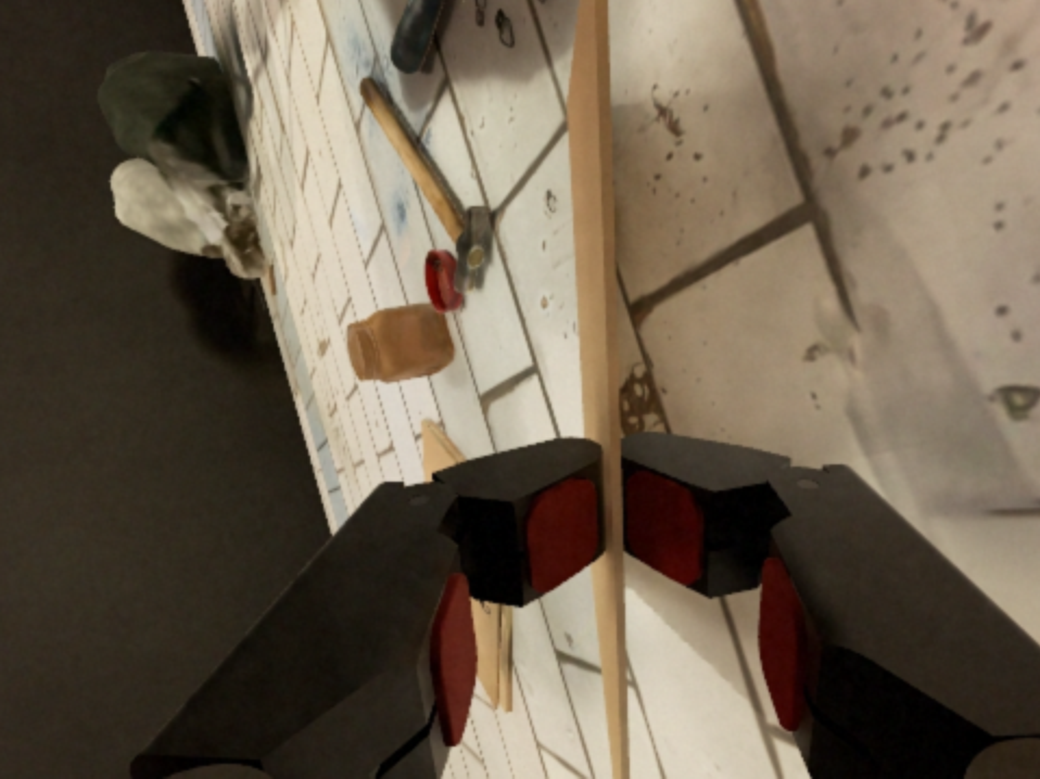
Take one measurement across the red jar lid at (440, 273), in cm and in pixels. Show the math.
Physical size ≈ 6.4 cm
Opposite edges: (436, 249), (447, 312)
Apparent size = √((447 − 436)² + (312 − 249)²) = 64 px
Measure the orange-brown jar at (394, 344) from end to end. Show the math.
Physical size ≈ 11.4 cm
Opposite edges: (347, 353), (449, 334)
Apparent size = √((449 − 347)² + (353 − 334)²) = 104 px
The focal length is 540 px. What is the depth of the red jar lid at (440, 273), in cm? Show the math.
Depth = focal length × physical size ÷ apparent size = 540 × 6.4 ÷ 64 = 54.0 cm
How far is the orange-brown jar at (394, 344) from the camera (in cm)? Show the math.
Depth = focal length × physical size ÷ apparent size = 540 × 11.4 ÷ 104 = 59.2 cm
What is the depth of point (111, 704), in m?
1.454
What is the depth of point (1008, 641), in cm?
9.7
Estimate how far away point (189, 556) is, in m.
1.606
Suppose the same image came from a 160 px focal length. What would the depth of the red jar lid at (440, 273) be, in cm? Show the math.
Depth = focal length × physical size ÷ apparent size = 160 × 6.4 ÷ 64 = 16.0 cm
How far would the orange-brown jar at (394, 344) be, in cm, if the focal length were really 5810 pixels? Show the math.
Depth = focal length × physical size ÷ apparent size = 5810 × 11.4 ÷ 104 = 636.9 cm
